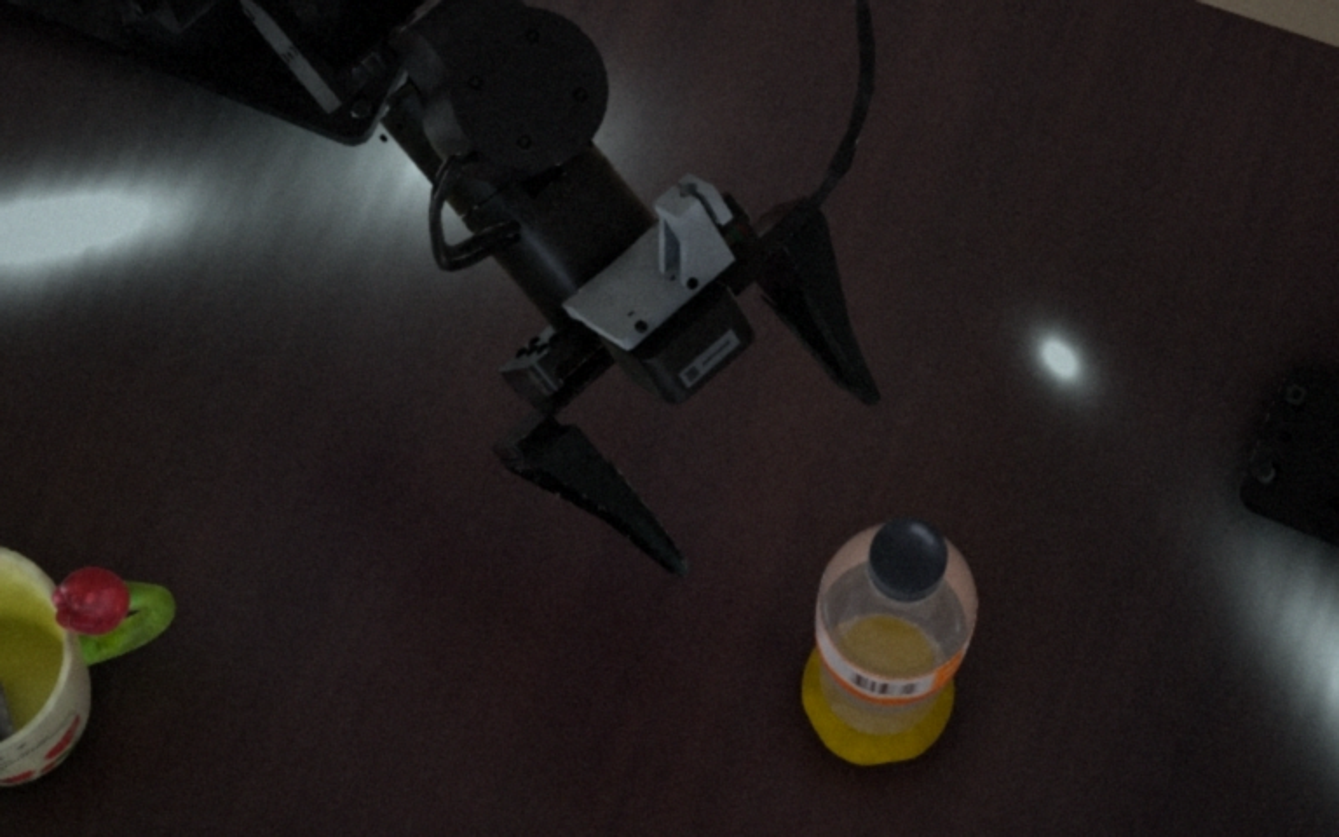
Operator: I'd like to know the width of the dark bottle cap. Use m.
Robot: 0.03 m
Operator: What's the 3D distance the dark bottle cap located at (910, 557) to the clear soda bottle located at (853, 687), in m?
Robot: 0.11 m
